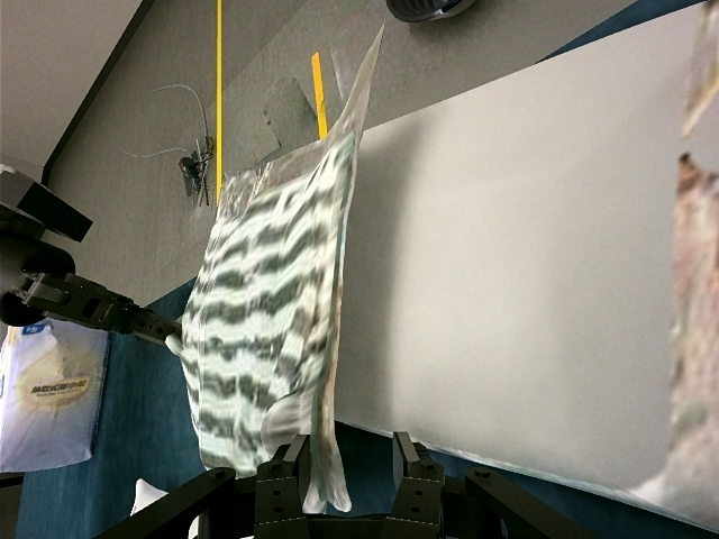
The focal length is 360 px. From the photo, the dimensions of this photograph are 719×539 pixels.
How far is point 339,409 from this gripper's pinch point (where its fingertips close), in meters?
0.048

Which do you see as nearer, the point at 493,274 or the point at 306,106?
the point at 493,274

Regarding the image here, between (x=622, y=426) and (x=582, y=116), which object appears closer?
(x=622, y=426)

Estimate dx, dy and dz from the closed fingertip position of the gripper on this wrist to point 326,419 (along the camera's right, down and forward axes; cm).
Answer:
(-1.2, -1.7, 0.2)

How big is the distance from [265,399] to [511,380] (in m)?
0.130

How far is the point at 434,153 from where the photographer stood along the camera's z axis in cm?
20.9

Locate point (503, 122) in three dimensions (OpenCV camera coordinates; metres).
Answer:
(0.075, -0.077, 0.187)

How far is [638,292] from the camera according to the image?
0.139 metres

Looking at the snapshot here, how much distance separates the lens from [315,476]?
167 millimetres

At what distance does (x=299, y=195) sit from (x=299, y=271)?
6.4 centimetres

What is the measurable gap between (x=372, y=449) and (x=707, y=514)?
0.503 ft

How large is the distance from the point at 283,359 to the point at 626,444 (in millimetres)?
152

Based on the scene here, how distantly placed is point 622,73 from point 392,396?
0.186m

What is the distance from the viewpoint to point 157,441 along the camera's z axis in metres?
0.390

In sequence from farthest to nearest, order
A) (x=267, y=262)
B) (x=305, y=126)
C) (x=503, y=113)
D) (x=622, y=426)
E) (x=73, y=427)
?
(x=305, y=126)
(x=73, y=427)
(x=267, y=262)
(x=503, y=113)
(x=622, y=426)

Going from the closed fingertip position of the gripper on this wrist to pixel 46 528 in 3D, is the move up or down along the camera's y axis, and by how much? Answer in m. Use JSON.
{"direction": "down", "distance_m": 0.311}

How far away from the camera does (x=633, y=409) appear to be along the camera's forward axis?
0.132 m

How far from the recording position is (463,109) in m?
0.209

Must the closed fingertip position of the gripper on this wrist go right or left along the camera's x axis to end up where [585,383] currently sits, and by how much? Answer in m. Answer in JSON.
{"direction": "right", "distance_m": 0.092}

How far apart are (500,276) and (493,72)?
43.73 inches

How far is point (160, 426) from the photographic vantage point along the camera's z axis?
1.291 ft

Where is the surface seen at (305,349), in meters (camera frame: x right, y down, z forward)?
(-0.027, 0.040, 0.179)

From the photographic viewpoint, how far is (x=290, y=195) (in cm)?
24.1

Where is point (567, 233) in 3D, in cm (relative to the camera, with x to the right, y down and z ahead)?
(8.9, -1.6, 15.3)

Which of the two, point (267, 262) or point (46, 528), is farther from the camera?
point (46, 528)

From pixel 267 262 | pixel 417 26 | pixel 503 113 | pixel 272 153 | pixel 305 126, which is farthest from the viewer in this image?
pixel 272 153

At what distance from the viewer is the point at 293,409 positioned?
0.550ft
